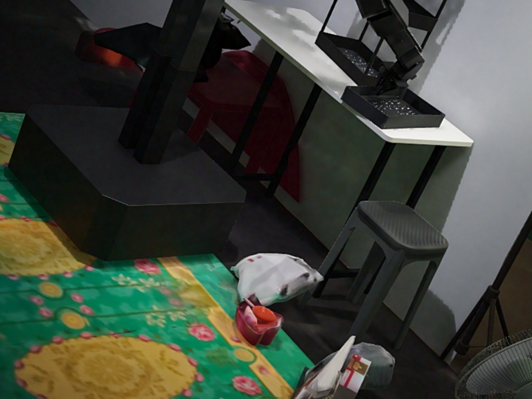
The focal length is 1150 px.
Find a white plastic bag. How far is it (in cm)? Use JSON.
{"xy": [258, 280], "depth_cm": 372.2}
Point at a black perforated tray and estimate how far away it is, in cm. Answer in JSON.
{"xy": [352, 95], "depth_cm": 364.4}
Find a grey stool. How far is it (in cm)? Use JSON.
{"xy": [413, 237], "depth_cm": 362.8}
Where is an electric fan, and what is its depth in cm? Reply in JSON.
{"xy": [517, 364], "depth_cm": 275.4}
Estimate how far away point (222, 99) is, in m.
4.29
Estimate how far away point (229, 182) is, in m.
3.89
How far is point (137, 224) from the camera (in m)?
3.54
